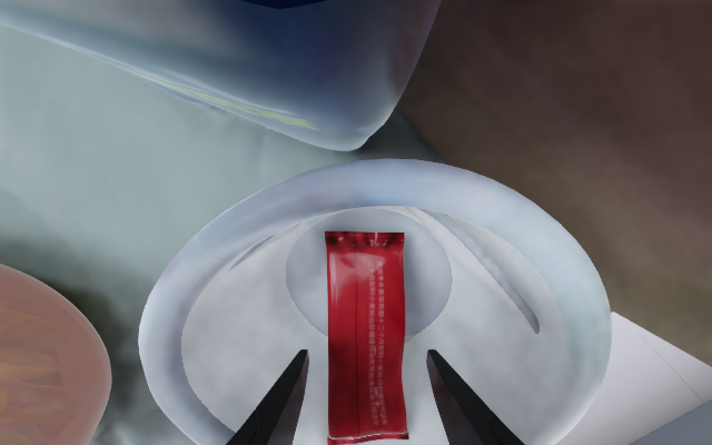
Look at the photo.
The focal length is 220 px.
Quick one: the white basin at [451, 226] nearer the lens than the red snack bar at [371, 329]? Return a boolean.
True
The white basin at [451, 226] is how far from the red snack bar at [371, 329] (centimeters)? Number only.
7.6
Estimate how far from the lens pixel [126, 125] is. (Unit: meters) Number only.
0.135
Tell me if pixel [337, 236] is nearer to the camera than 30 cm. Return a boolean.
True
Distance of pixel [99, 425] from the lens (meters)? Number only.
0.198
